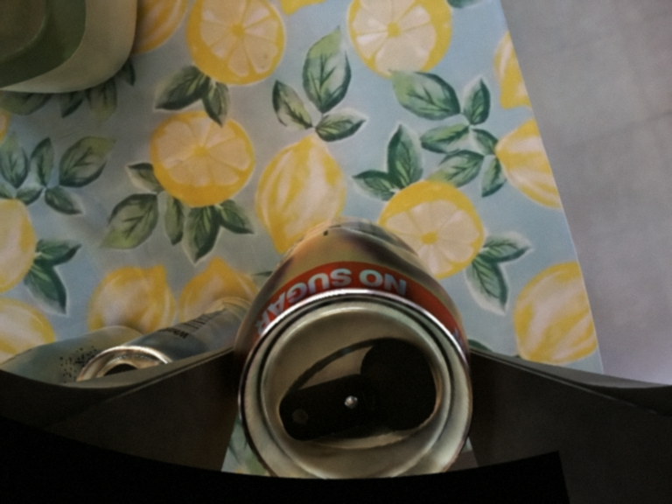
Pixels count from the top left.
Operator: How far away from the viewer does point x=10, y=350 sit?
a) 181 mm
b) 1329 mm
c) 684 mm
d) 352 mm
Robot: d
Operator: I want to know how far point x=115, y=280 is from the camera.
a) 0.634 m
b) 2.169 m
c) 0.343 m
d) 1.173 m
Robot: c
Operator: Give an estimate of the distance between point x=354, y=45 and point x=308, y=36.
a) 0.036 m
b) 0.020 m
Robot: a
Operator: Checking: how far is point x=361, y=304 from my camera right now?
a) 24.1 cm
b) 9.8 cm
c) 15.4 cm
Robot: b
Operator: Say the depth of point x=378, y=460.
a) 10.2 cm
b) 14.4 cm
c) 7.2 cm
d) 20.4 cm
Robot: a
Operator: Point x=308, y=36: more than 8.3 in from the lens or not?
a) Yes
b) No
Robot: a
